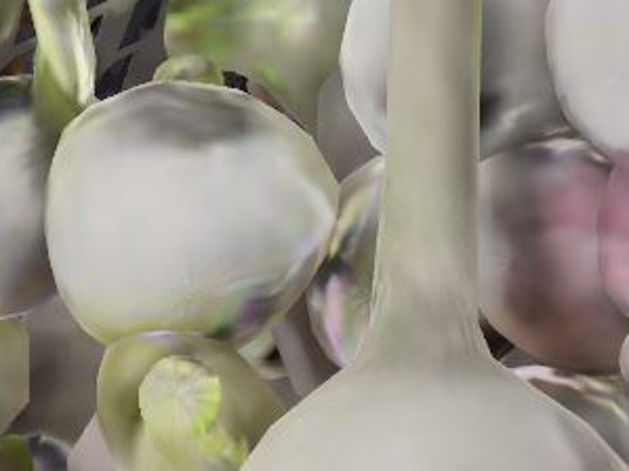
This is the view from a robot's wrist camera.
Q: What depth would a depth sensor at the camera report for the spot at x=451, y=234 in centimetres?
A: 22.3
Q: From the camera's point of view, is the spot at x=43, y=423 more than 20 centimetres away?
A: yes
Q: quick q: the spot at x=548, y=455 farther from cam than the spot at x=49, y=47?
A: no
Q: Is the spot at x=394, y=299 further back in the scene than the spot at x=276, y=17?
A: no
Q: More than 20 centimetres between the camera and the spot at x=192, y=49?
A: yes
